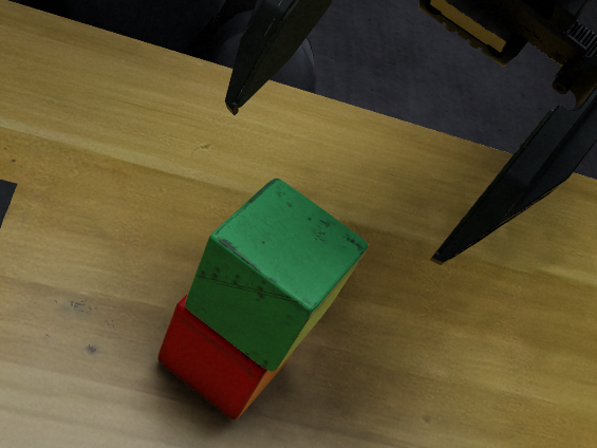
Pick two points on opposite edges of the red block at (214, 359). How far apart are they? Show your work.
Actual size: about 4.4 cm
Edges: (165, 334), (266, 386)
Apparent size = sqrt((266 - 165)^2 + (386 - 334)^2) = 114 px
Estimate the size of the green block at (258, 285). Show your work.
Actual size: about 5.5 cm
Edges: (221, 335), (318, 206)
Apparent size = sqrt((318 - 221)^2 + (335 - 206)^2) = 161 px
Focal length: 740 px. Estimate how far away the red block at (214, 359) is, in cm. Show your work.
Depth = focal length * actual size / apparent size = 740 * 4.4 / 114 = 28.6 cm
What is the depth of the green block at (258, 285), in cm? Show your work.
Depth = focal length * actual size / apparent size = 740 * 5.5 / 161 = 25.3 cm
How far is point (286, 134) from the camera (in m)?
0.390
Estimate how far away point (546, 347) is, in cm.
36.1
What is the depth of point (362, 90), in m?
1.785
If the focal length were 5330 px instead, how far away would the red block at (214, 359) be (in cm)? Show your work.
Depth = focal length * actual size / apparent size = 5330 * 4.4 / 114 = 205.7 cm
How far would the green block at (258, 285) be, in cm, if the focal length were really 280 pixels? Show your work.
Depth = focal length * actual size / apparent size = 280 * 5.5 / 161 = 9.6 cm
